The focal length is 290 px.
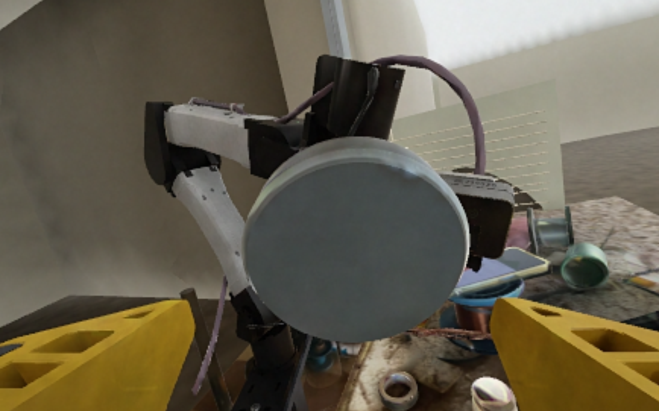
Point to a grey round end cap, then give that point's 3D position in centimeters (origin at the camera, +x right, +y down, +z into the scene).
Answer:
(345, 235), at (0.6, 1.0, 9.7)

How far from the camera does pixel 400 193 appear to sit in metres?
0.090

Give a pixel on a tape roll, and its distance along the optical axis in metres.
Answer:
(404, 404), 0.354 metres

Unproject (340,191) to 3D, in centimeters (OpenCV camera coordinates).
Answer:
(0.4, -0.4, 9.0)

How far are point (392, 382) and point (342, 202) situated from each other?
39.7cm

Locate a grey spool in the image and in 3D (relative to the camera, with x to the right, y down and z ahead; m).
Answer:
(564, 234), at (0.476, 0.058, 0.574)

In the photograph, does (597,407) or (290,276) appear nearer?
(597,407)

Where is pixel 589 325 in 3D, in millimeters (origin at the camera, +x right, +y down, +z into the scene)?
(62, 28, 67)

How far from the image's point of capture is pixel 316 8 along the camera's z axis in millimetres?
1261

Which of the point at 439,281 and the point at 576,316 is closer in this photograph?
the point at 576,316

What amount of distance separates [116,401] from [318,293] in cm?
6.0

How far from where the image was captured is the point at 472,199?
0.538 ft

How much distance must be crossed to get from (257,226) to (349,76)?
0.168 metres

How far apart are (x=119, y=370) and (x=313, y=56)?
1.439m

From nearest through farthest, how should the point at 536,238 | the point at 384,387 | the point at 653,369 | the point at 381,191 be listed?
1. the point at 653,369
2. the point at 381,191
3. the point at 384,387
4. the point at 536,238

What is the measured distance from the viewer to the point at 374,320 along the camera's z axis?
0.112m

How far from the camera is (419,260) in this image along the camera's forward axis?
100mm

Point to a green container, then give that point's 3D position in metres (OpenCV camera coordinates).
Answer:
[582,270], at (0.434, 0.112, 0.485)

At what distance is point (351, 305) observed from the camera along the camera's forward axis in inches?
4.29

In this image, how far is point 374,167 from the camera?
3.41 inches

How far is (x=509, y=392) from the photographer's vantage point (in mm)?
270
